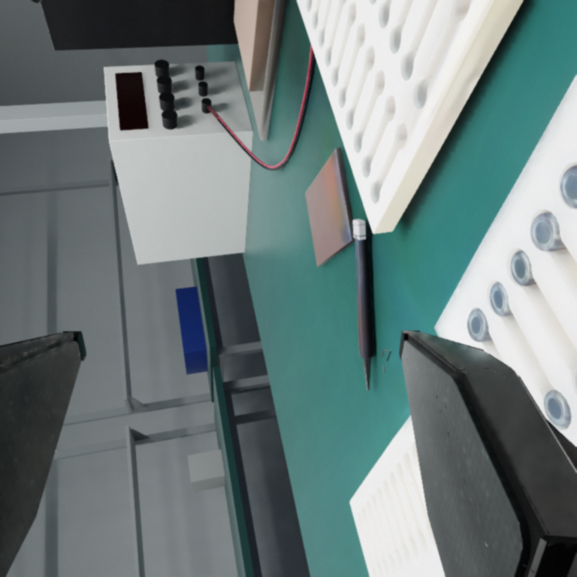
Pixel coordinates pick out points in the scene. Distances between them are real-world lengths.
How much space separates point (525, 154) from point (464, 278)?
4.3cm

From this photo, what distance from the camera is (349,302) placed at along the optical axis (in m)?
0.363

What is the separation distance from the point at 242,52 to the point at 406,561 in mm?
447

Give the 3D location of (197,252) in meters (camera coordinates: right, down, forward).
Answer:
(-0.139, -0.056, 0.820)

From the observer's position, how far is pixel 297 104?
42.8cm

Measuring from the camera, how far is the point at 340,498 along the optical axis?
1.496 feet

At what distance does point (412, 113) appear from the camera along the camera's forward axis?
21.0 centimetres

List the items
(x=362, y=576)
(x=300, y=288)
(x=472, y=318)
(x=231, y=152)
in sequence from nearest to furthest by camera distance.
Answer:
(x=472, y=318)
(x=362, y=576)
(x=300, y=288)
(x=231, y=152)

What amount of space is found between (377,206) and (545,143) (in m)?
0.121

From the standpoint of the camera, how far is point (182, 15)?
0.535 m

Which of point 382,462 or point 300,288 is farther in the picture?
point 300,288

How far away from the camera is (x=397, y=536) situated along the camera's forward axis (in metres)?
0.310

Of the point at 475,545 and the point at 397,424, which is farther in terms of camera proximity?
the point at 397,424

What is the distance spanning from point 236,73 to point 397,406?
1.742ft

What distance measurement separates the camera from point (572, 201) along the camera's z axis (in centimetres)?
12.7

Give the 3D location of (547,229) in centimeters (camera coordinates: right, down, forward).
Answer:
(6.7, -1.5, 13.9)

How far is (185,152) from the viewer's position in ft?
2.111
